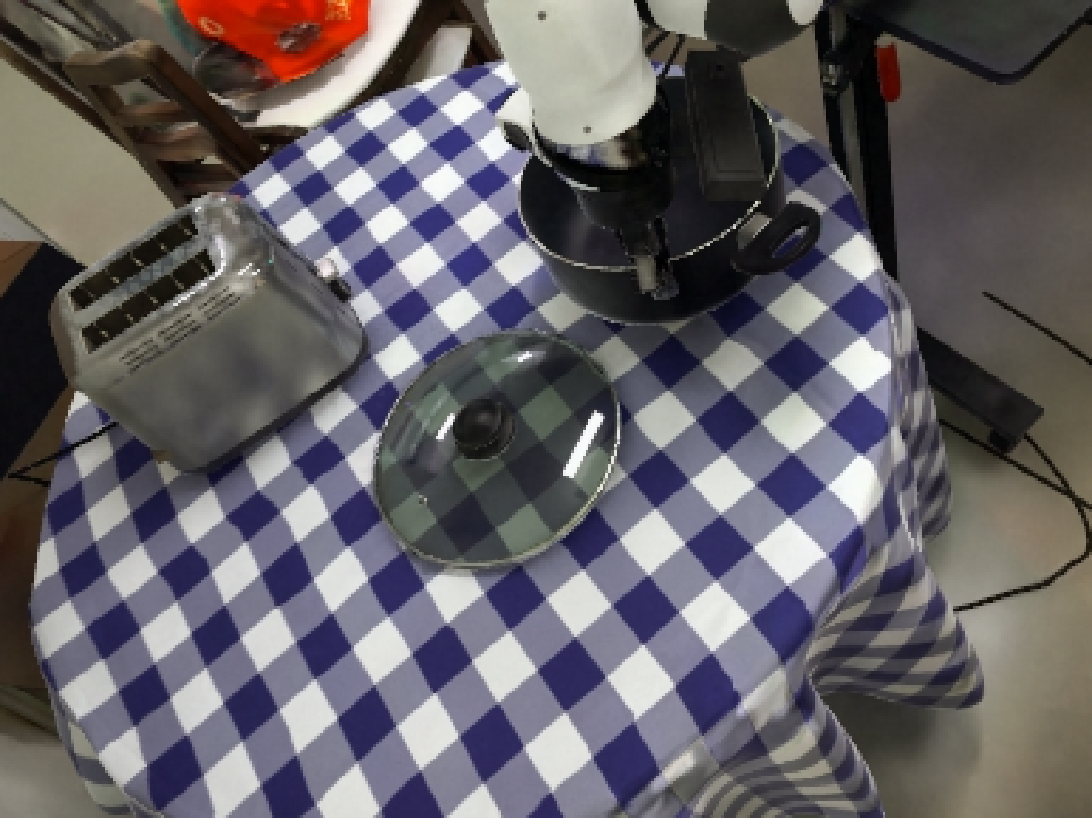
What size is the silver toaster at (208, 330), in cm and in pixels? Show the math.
Real size ≈ 23.7 cm
Endpoints: (96, 406), (313, 261)
Size in pixels = sqrt((313 - 96)^2 + (406 - 261)^2) = 261 px
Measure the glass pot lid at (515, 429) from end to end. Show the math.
Real size ≈ 24.8 cm
Endpoints: (401, 544), (592, 354)
Size in pixels = sqrt((592 - 401)^2 + (544 - 354)^2) = 269 px
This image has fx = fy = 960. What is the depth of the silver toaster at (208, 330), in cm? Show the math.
Distance = focal length * real size / size in pixels = 960 * 23.7 / 261 = 87.2 cm
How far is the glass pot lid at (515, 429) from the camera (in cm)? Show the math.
Distance = focal length * real size / size in pixels = 960 * 24.8 / 269 = 88.5 cm
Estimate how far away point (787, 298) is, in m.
0.91
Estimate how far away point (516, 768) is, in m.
0.76
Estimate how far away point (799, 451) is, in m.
0.83
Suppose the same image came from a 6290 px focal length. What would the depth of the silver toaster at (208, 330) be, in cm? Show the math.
Distance = focal length * real size / size in pixels = 6290 * 23.7 / 261 = 571.2 cm
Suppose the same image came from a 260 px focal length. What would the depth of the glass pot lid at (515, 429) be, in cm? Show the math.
Distance = focal length * real size / size in pixels = 260 * 24.8 / 269 = 24.0 cm
